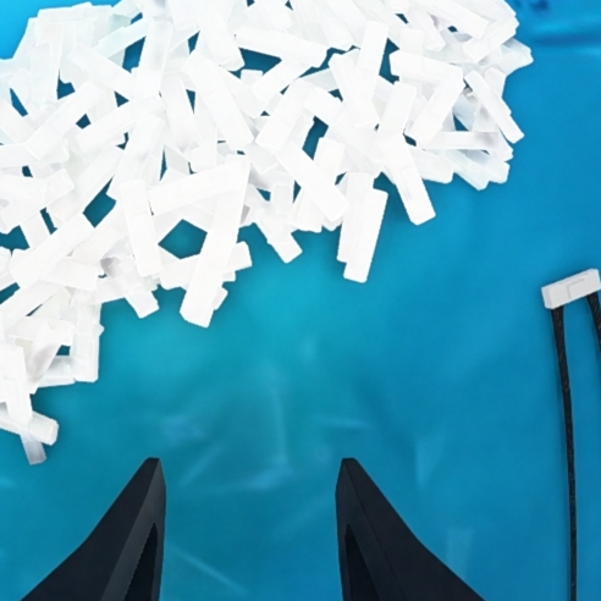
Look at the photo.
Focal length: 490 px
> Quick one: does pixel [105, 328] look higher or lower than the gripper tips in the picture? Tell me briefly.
Pixel [105, 328] is higher in the picture.
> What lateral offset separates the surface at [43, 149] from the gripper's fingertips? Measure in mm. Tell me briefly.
64 millimetres left, approximately.
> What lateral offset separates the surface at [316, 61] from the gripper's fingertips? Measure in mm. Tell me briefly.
21 millimetres right, approximately.
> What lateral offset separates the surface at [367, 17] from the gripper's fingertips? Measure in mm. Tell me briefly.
42 millimetres right, approximately.
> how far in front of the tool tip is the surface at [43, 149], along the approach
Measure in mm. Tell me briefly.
71 millimetres ahead.
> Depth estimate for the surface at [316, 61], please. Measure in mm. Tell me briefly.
It's 134 millimetres away.
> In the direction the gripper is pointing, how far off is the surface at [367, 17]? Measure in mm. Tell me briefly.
Approx. 111 millimetres.
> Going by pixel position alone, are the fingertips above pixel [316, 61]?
No.
